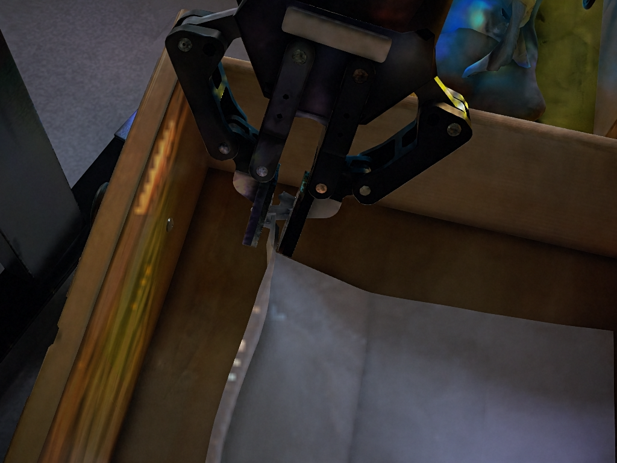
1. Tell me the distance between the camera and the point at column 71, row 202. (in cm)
Around 97.2 centimeters
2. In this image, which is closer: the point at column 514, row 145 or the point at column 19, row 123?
The point at column 514, row 145
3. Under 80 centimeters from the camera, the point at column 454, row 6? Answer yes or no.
Yes
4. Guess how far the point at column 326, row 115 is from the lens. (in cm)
Around 33.1 centimeters
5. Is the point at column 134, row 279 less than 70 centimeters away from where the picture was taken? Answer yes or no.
Yes
